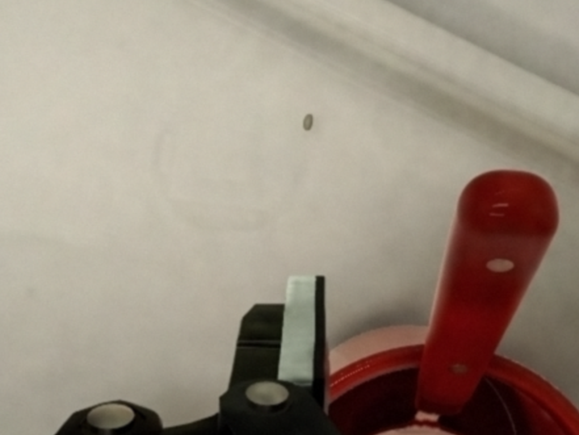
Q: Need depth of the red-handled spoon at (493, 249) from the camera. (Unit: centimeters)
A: approximately 16.0 cm
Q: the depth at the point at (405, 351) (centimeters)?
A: approximately 23.0 cm
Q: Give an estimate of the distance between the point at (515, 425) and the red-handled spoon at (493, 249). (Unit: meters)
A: approximately 0.164 m
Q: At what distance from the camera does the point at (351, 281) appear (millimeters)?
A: approximately 311 mm
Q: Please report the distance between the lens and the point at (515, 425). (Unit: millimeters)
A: approximately 307 mm
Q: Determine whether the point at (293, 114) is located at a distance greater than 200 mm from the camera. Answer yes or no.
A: yes
